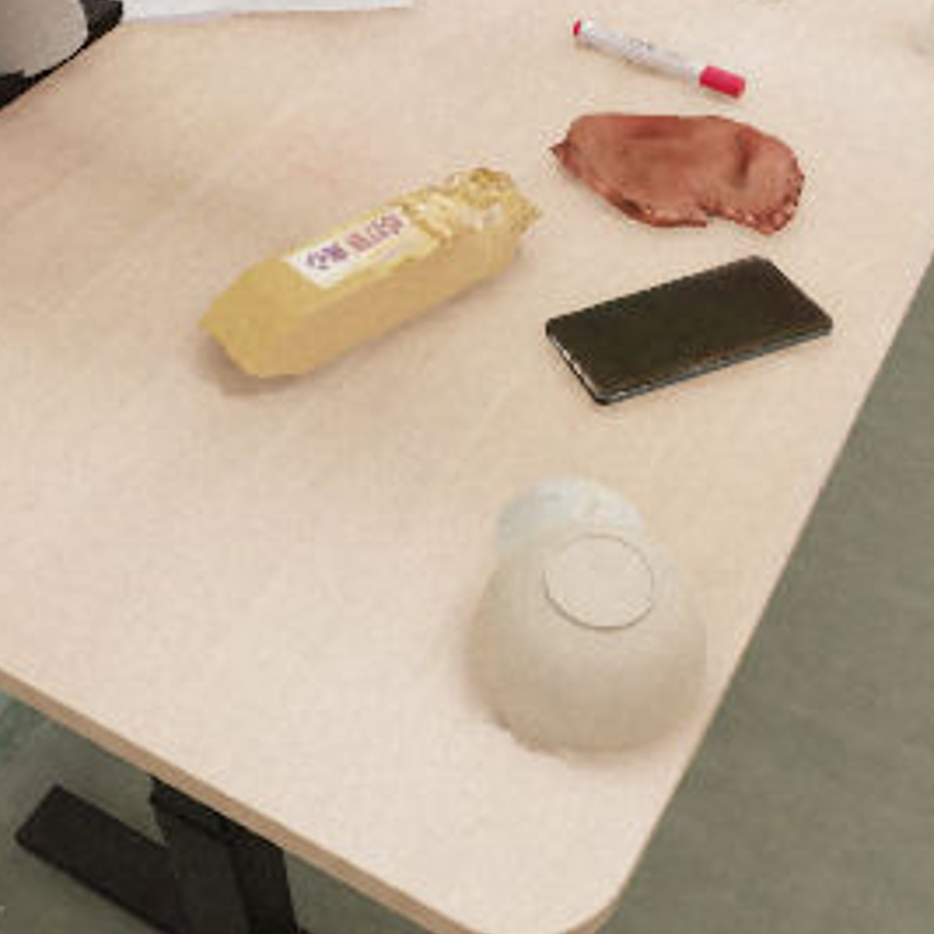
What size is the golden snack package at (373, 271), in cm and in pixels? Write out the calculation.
Real span ≈ 21.5 cm
Opposite edges: (224, 346), (526, 195)
Span in the image = √((526 - 224)² + (346 - 195)²) = 338 px
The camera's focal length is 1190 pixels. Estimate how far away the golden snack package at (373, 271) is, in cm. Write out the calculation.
Depth = focal length × real span / span in the image = 1190 × 21.5 / 338 = 75.7 cm
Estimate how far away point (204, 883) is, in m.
1.014
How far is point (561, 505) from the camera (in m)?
0.639
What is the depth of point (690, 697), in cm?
55.0
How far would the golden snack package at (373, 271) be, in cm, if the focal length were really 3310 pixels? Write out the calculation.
Depth = focal length × real span / span in the image = 3310 × 21.5 / 338 = 210.5 cm
